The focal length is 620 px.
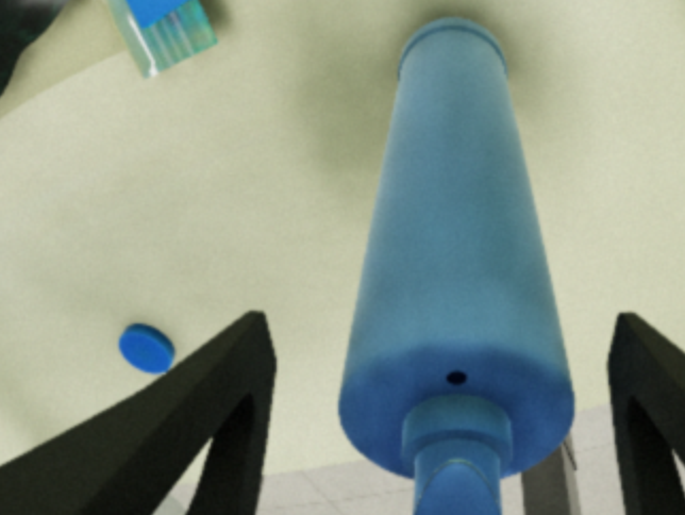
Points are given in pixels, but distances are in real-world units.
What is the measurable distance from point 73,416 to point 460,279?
439 millimetres

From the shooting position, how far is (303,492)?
182.8cm

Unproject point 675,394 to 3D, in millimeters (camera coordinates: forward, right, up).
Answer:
(73, 43, -19)

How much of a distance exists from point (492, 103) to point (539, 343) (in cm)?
9.3

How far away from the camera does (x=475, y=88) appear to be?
17.1 cm

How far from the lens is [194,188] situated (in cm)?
30.6

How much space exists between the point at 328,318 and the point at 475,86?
0.197m

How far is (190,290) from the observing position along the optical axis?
34.9 centimetres

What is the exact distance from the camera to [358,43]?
0.819 feet

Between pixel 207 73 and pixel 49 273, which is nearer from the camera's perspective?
pixel 207 73

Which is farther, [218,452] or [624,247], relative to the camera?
[624,247]

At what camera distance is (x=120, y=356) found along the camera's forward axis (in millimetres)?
396

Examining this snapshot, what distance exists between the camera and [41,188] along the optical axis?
1.061 ft

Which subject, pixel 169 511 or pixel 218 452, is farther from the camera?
pixel 169 511

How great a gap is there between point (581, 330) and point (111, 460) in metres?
0.307

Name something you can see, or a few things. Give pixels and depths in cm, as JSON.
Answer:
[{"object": "blue valve cap", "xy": [137, 350], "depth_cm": 37.5}, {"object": "blue hand air pump", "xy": [473, 405], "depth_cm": 9.5}]

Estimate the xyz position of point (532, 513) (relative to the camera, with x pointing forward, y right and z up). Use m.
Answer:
(0.553, 0.174, -0.253)

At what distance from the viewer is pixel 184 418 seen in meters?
0.079
